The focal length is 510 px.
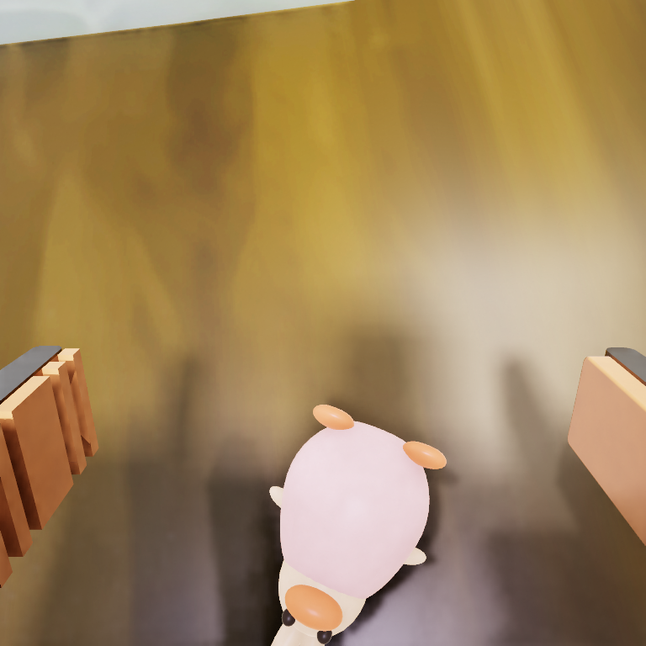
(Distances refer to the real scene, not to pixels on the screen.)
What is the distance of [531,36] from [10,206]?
0.549 feet

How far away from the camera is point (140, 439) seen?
0.391ft

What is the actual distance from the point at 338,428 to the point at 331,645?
45 mm

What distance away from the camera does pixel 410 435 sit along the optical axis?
0.380 ft

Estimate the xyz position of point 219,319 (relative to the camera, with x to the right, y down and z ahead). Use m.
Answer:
(-0.027, -0.001, 0.130)

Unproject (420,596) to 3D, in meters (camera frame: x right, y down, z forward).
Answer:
(0.020, 0.056, 0.103)

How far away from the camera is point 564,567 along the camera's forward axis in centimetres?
10.4

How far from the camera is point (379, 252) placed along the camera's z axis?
5.29 inches

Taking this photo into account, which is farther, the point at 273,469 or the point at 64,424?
the point at 273,469

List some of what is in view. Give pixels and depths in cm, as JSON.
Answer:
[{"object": "small pink animal toy", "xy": [362, 472], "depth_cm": 8.7}]

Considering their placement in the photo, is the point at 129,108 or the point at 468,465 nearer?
the point at 468,465

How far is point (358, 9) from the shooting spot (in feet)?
0.558

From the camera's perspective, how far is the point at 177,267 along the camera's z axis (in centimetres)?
13.6

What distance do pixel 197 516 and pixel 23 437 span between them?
64 mm

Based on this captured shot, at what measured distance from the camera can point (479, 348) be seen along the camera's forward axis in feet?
0.402

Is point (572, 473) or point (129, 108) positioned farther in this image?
point (129, 108)

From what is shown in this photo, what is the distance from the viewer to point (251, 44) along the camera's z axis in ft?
0.548

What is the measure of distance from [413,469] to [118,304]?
87 millimetres
